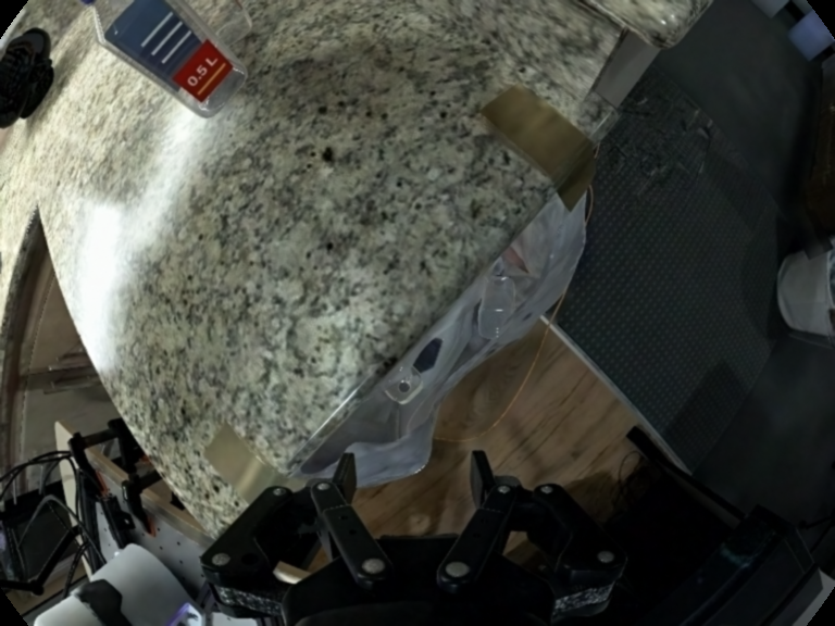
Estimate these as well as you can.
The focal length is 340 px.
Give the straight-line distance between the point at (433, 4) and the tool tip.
Around 342 millimeters to the point at (433, 4).

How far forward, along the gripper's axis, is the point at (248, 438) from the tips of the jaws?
That'd be 41 millimeters.

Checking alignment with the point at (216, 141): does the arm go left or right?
That's left.

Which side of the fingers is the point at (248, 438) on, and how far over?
Estimate: 125 millimeters left.

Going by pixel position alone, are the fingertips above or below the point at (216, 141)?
The fingertips appear below the point at (216, 141) in the image.

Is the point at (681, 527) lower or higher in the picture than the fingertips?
In the picture, the point at (681, 527) appears lower than the fingertips.

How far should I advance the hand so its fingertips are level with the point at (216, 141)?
Looks like 60 millimeters.

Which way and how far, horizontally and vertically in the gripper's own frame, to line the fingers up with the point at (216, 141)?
The gripper should go 168 millimeters left and 229 millimeters up.

